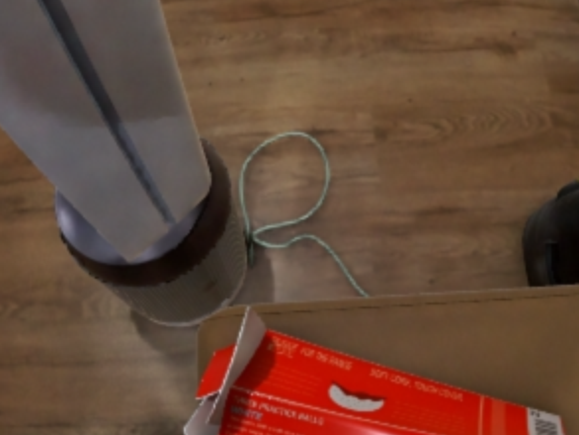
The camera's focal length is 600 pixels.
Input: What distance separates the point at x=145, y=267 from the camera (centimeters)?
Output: About 64.6 cm from the camera.
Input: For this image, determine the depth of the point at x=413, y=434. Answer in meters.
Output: 0.191 m, roughly.
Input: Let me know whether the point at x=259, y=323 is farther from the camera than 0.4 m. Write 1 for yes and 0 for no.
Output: 0
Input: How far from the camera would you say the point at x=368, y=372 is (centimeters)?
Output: Approximately 23.0 cm.
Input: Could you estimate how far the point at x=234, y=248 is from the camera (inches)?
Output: The depth is 31.9 in.
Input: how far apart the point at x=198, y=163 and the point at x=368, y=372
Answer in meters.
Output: That's roughly 0.334 m.
